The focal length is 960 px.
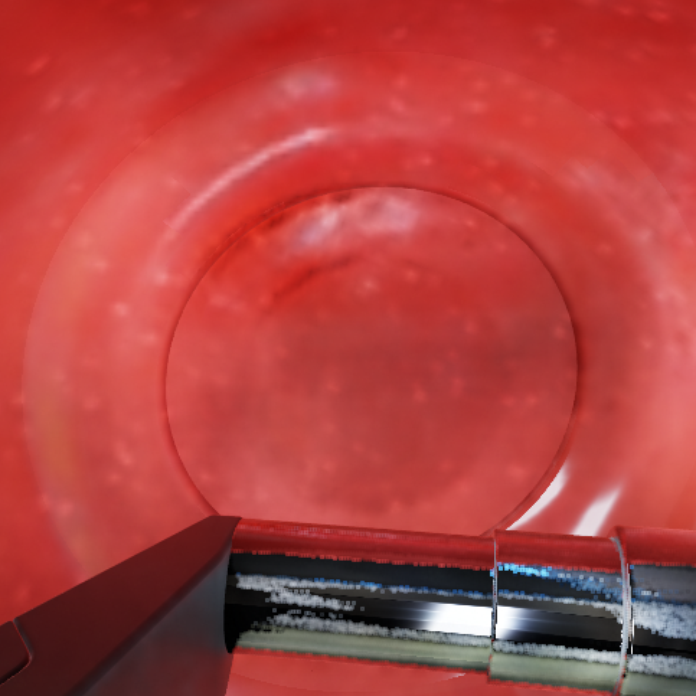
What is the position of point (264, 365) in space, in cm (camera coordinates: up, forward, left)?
(-0.3, 15.3, 1.3)

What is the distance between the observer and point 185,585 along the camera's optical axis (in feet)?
0.28

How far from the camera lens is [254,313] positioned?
0.491 ft

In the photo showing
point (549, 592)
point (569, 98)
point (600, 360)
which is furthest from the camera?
point (600, 360)

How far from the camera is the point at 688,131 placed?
0.13m

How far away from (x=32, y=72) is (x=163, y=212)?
0.04m

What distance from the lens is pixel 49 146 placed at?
0.395ft

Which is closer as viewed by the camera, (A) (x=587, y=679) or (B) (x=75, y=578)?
(A) (x=587, y=679)

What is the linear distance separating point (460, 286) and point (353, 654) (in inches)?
2.76

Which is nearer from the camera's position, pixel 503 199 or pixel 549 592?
pixel 549 592

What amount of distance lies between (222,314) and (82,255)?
0.90 inches

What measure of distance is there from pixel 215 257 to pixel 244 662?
0.07m

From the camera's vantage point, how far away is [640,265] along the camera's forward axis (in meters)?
0.15

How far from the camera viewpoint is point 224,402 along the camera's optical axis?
0.506 feet

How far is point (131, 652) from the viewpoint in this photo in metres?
0.07

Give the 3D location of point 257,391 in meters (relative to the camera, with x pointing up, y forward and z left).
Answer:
(-0.007, 0.154, 0.014)

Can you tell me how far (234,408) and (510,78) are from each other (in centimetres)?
6.6

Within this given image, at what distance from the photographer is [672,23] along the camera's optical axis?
11.4 cm

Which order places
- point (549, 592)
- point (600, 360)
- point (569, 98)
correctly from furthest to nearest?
point (600, 360) → point (569, 98) → point (549, 592)

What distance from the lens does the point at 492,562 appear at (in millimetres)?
96

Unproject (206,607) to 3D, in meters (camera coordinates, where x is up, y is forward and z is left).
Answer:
(-0.024, 0.090, 0.013)

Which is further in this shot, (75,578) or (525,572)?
(75,578)

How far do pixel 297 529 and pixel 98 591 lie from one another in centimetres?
2.4
